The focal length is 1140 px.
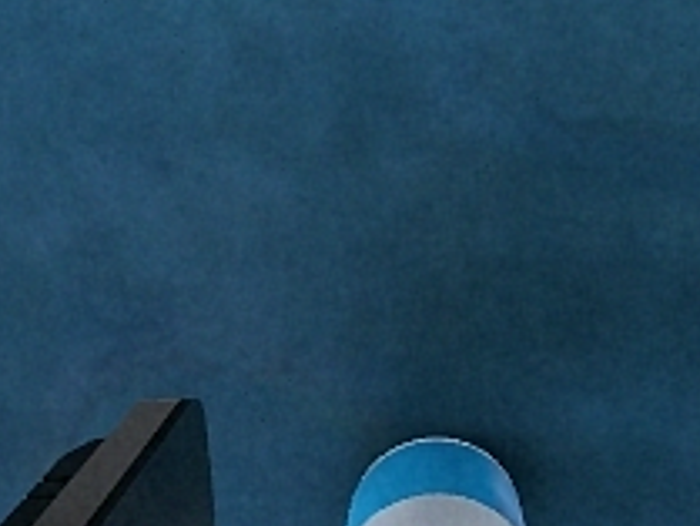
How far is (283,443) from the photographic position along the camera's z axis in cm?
32.5

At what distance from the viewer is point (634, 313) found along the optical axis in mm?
309

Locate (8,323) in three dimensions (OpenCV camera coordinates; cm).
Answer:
(-8.7, 1.6, 32.4)

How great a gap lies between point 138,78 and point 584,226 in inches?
4.76

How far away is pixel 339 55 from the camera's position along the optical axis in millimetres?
302

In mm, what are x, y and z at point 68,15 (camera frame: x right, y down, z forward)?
(-68, -62, 307)

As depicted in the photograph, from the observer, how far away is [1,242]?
1.049 ft

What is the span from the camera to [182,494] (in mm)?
142

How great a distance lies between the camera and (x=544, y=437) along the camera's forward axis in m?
0.318

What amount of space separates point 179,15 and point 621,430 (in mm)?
162

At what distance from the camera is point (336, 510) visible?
1.075ft

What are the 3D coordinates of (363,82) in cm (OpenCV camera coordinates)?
(0.4, -4.7, 30.3)

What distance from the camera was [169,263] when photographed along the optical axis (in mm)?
317

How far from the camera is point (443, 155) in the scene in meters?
0.305
